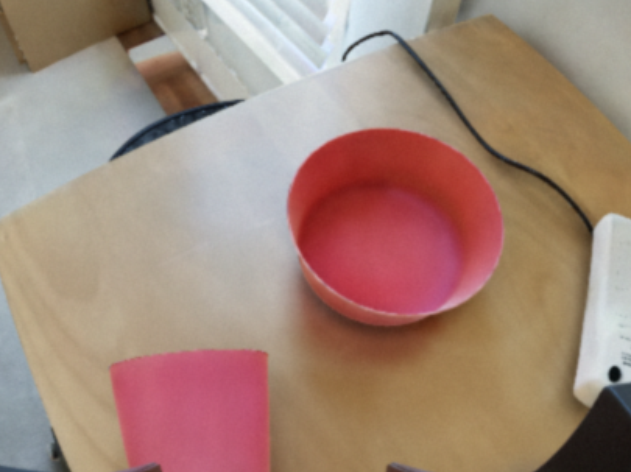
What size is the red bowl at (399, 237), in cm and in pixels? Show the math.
True span ≈ 12.1 cm
Edge pixels: (297, 255), (492, 188)
Apparent span = √((492 − 297)² + (255 − 188)²) = 206 px
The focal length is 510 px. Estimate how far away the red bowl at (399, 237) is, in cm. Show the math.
Distance from the camera = focal length × true span ÷ apparent span = 510 × 12.1 ÷ 206 = 30.0 cm
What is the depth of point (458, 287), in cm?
27.8
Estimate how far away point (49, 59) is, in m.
1.472
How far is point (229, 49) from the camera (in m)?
1.156
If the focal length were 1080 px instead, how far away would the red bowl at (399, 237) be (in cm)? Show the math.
Distance from the camera = focal length × true span ÷ apparent span = 1080 × 12.1 ÷ 206 = 63.4 cm
